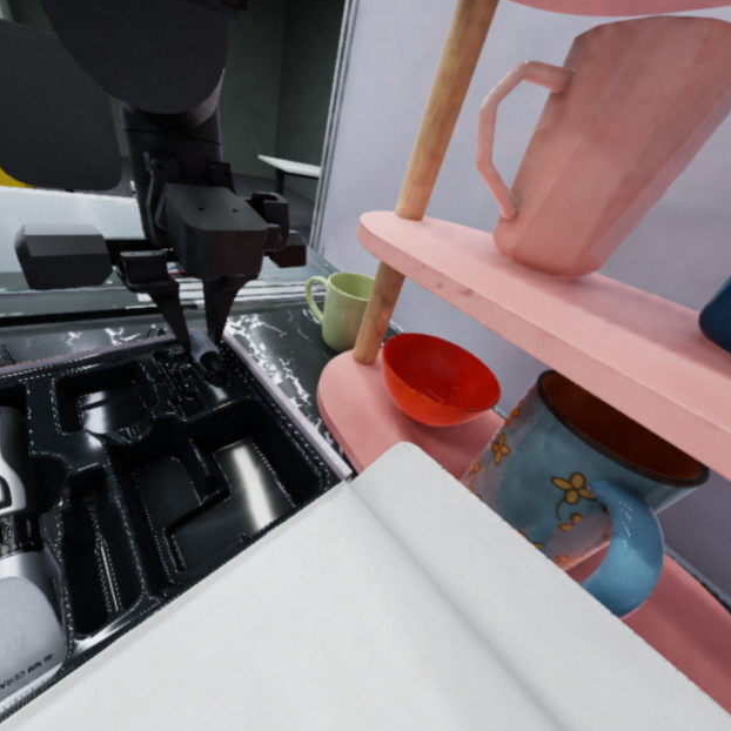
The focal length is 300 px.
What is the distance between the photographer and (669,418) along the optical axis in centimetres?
10.7

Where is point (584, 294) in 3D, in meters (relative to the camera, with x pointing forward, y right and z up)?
(0.192, 0.127, 0.044)

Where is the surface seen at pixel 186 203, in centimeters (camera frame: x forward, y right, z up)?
(15.3, -10.3, 9.2)

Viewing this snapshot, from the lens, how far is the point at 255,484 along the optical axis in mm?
226

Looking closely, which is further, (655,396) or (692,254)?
(692,254)

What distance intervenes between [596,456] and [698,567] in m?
0.319

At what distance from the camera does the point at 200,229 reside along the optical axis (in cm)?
14.2

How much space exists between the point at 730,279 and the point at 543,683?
20.1cm

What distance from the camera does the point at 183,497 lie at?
0.203 meters

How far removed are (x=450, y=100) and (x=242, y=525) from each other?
0.338 m

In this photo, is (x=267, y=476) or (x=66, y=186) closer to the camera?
(x=267, y=476)

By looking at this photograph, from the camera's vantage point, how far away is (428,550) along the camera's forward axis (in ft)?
0.546

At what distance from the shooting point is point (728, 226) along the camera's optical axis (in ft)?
0.910

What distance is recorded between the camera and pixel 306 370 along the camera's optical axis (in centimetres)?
37.1

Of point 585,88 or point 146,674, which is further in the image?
point 585,88

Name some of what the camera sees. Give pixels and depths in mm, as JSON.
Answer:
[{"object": "pink mug", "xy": [582, 201], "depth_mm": 177}]

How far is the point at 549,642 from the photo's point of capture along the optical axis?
0.138m

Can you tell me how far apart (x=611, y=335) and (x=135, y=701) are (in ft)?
0.763
